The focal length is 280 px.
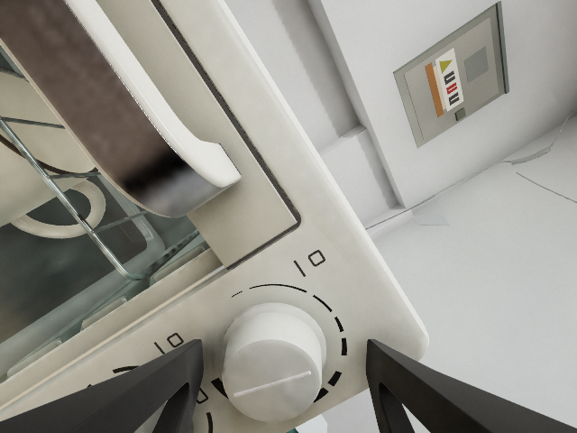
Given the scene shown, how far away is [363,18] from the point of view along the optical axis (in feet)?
4.08

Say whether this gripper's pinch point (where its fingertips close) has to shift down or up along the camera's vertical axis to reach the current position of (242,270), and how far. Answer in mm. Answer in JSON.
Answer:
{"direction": "up", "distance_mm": 32}

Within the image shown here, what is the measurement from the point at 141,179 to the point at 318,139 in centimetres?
167.6

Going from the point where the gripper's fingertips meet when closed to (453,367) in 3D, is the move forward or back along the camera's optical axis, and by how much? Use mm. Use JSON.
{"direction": "forward", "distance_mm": 1090}

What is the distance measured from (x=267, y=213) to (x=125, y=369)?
0.08 metres

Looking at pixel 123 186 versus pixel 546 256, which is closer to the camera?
pixel 123 186

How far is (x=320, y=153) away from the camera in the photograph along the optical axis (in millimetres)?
1667

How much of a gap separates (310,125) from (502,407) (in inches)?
65.07

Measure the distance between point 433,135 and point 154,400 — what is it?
1831 millimetres

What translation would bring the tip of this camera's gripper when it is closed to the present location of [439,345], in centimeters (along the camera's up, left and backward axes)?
(-52.6, -67.9, -117.4)

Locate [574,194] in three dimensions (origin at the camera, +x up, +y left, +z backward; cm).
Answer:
(11.1, -143.8, -143.1)

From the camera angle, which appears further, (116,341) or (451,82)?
(451,82)

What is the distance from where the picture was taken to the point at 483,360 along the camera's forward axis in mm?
1159

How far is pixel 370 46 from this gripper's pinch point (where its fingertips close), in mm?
1509

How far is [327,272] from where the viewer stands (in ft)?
0.33

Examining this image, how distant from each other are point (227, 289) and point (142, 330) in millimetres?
36

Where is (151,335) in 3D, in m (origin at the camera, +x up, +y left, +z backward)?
(-0.044, 0.051, -0.106)

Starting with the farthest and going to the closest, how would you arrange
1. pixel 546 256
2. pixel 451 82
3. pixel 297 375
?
pixel 451 82
pixel 546 256
pixel 297 375

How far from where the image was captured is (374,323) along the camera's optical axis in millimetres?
105

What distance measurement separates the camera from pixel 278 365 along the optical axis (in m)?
0.09

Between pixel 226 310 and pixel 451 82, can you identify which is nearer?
pixel 226 310

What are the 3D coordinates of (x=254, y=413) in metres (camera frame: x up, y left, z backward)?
(-0.064, 0.011, -0.093)

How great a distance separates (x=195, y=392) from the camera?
96 millimetres

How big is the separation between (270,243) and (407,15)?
157.9 centimetres

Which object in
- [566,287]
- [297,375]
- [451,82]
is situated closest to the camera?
[297,375]

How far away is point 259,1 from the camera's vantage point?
1272 mm

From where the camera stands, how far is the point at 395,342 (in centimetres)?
10.6
